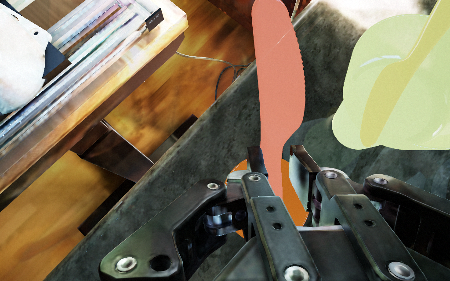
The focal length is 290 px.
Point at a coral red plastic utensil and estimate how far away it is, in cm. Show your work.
Position in the image: (287, 117)
Endpoints: (259, 100), (304, 97)
Span in pixels = √((304 − 259)² + (100 − 97)²) = 45 px
True span ≈ 2.1 cm
Depth = focal length × true span / span in pixels = 290 × 2.1 / 45 = 13.5 cm
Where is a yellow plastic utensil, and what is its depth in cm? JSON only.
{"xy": [401, 77], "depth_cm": 22.5}
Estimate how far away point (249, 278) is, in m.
0.077
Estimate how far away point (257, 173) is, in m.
0.128
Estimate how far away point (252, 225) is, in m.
0.100
